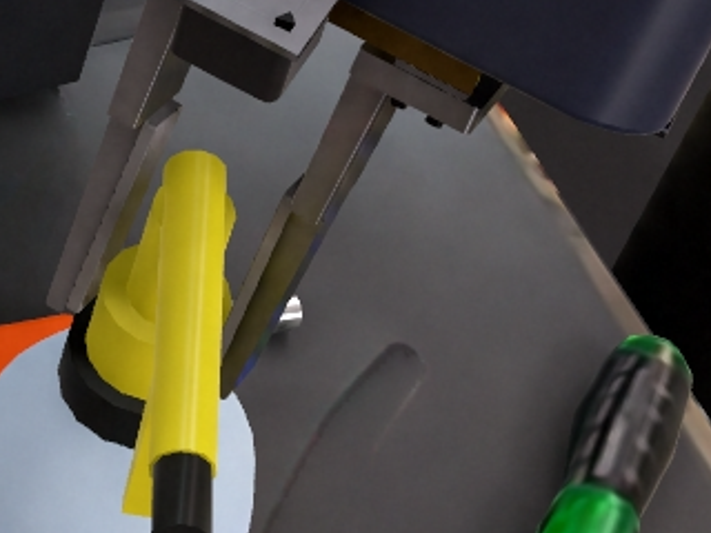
The z-distance from the camera to point (72, 165) is 1048 mm.
The depth at point (41, 507) is 704 mm.
The depth at point (574, 314) is 1069 mm.
Comparing point (663, 480) and point (656, 25), the smaller distance from the camera belongs to point (656, 25).
For point (456, 125) versus point (12, 76), closer to the camera is point (456, 125).
